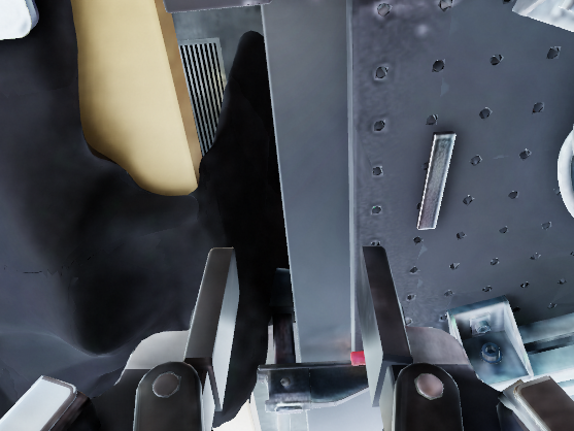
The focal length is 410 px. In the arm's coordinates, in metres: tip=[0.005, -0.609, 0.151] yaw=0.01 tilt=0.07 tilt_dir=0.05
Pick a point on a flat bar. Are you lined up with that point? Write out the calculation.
Flat bar: at (436, 187)
Going straight down, the gripper lands at: (282, 117)
Error right in the picture: about 0.079 m
Error up in the picture: about -0.034 m
Picture right, in the arm's axes = (cos(yaw), sin(yaw)) = (cos(0.01), sin(0.01)) = (1.000, 0.010)
Picture up, in the arm's axes = (-sin(yaw), cos(yaw)) = (-0.010, 1.000)
Move = error right * picture right + error up * picture up = 0.079 * (1.000, 0.010) + (-0.034) * (-0.010, 1.000) = (0.079, -0.033) m
Goal = tip + move = (0.005, -0.609) + (0.079, -0.033) = (0.084, -0.642) m
Distance to move = sqrt(0.079^2 + (-0.033)^2) = 0.086 m
Lined up (within 0.02 m)? 0.086 >= 0.02, so no
